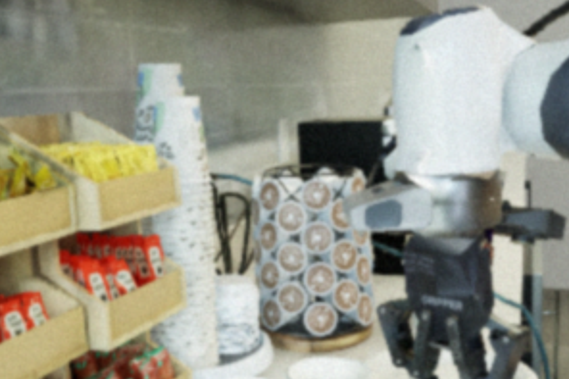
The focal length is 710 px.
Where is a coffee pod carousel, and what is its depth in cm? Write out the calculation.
Position in the image: (283, 206)
Edge pixels: (255, 262), (365, 254)
Size in pixels = √((365 - 255)² + (262 - 254)²) = 110 px
Real size ≈ 17.0 cm
Depth = focal length · real size / size in pixels = 710 · 17.0 / 110 = 109.7 cm
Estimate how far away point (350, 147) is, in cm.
148.9
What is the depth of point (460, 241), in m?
0.575
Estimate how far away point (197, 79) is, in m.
1.418
